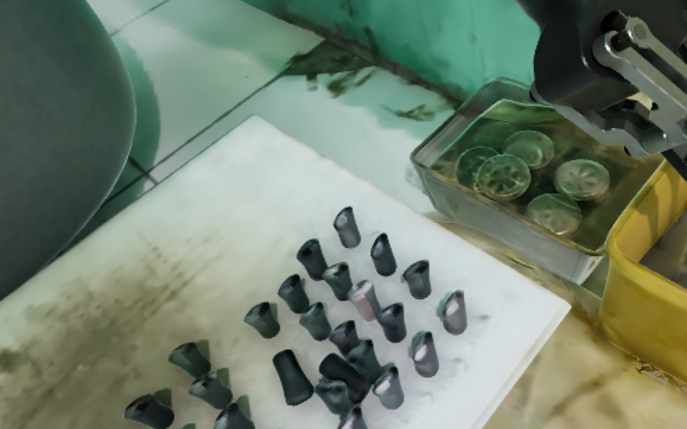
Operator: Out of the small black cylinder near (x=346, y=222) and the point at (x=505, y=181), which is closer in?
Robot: the small black cylinder near (x=346, y=222)
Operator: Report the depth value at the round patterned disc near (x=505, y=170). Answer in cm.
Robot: 36.4 cm
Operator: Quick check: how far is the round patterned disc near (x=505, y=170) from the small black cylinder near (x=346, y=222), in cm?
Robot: 16.4 cm
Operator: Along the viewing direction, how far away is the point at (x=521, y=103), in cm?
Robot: 41.6 cm
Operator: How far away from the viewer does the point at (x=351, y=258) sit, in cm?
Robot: 26.7 cm
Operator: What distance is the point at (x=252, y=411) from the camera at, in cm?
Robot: 23.0 cm
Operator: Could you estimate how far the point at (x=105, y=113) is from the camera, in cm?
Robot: 43.3 cm
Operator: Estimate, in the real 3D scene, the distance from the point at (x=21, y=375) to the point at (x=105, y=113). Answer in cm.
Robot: 23.5 cm
